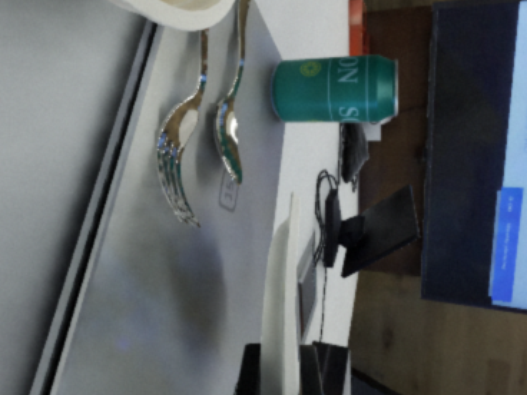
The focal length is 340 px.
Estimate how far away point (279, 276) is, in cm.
14.0
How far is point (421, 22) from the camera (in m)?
1.351
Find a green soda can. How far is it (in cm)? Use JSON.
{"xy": [321, 99], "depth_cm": 32.4}
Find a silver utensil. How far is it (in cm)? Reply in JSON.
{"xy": [221, 129], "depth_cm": 24.0}
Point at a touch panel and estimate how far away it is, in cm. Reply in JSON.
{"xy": [365, 245], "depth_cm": 73.0}
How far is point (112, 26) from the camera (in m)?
0.171
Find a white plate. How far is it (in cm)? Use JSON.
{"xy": [279, 319], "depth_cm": 12.7}
